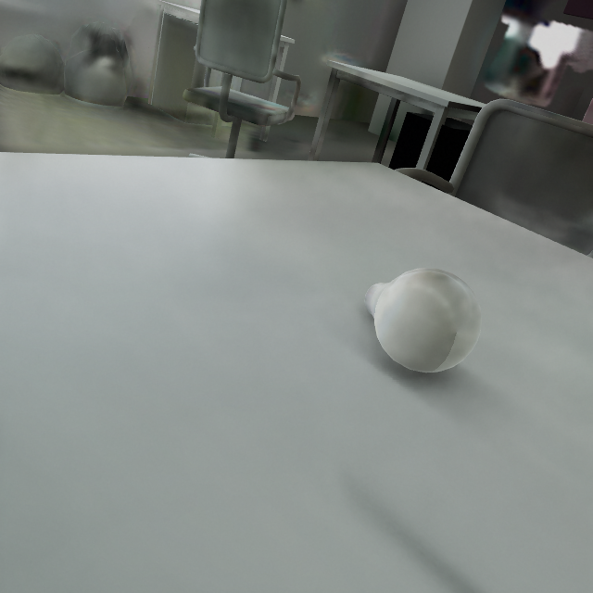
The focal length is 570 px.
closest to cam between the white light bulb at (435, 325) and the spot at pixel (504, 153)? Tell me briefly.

the white light bulb at (435, 325)

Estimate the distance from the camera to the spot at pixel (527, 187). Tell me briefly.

Somewhere near 1.48 m.

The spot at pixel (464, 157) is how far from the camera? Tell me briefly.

Maybe 1.52 m.

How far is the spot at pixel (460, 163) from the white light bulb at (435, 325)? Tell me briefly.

I get 1.31 m.

